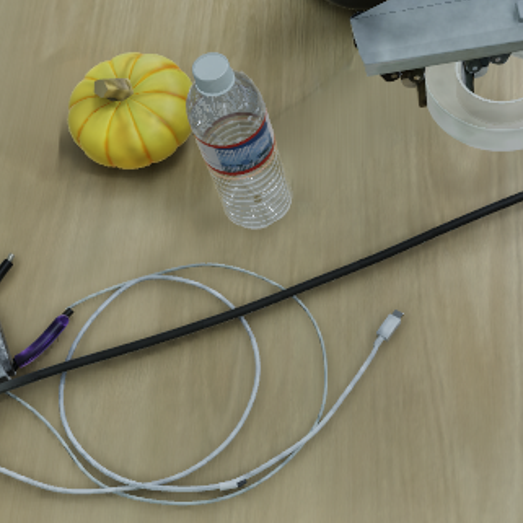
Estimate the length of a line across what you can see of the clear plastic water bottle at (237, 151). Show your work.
Real size ≈ 6.0 cm
Edges: (205, 162), (275, 139)
Size in pixels = √((275 - 205)² + (162 - 139)²) = 74 px
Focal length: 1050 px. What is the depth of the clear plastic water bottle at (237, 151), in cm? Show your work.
Depth = focal length · real size / size in pixels = 1050 · 6.0 / 74 = 85.1 cm
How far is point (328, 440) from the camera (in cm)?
82.7
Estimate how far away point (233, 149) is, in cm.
83.2
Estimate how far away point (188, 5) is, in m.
1.094
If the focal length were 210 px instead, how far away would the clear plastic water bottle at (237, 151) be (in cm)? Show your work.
Depth = focal length · real size / size in pixels = 210 · 6.0 / 74 = 17.0 cm
